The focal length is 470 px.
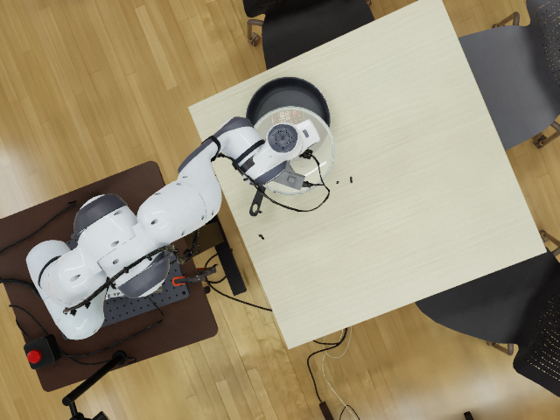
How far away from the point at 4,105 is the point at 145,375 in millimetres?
1590

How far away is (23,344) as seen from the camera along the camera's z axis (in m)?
2.54

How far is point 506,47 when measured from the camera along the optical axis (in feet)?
5.87

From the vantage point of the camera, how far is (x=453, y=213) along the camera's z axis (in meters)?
1.55

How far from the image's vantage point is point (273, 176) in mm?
1150

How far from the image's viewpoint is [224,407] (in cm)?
242.2

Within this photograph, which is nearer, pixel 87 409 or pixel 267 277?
pixel 267 277

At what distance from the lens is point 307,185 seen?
50.34 inches

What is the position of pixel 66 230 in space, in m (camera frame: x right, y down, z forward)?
(-0.701, 0.068, 1.562)

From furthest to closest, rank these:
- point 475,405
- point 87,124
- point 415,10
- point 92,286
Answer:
1. point 87,124
2. point 475,405
3. point 415,10
4. point 92,286

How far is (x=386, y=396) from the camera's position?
7.593 feet

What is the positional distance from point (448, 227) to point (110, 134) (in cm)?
171.3

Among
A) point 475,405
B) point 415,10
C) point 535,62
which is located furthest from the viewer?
point 475,405

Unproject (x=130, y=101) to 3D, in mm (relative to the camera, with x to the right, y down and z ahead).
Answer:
(-752, -549, 2392)

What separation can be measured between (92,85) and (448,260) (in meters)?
1.91

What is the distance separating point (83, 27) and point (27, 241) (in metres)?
1.33

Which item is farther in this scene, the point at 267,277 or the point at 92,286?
the point at 267,277

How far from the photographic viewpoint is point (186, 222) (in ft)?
3.03

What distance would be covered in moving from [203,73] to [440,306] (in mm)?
1529

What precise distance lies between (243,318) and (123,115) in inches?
47.00

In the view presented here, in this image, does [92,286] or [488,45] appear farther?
[488,45]

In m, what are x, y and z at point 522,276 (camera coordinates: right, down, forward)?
(0.936, 0.255, 1.829)

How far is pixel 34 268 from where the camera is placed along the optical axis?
1.11m
